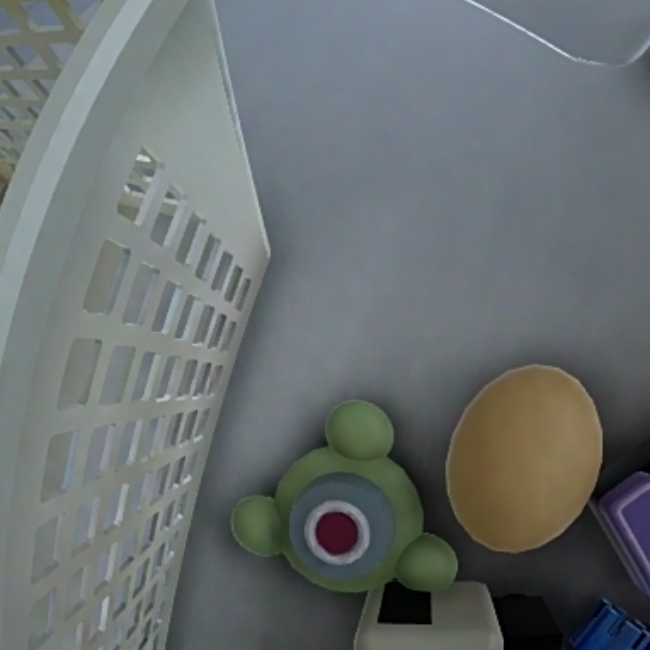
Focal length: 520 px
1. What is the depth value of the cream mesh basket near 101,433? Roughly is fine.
15cm.
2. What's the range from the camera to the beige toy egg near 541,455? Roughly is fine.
9cm.
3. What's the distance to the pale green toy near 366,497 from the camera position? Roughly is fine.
11cm.
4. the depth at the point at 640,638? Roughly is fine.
10cm.
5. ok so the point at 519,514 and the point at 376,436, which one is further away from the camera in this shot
The point at 376,436.
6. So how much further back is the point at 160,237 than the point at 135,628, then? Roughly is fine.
5cm.
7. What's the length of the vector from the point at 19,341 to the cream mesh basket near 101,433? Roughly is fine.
12cm.
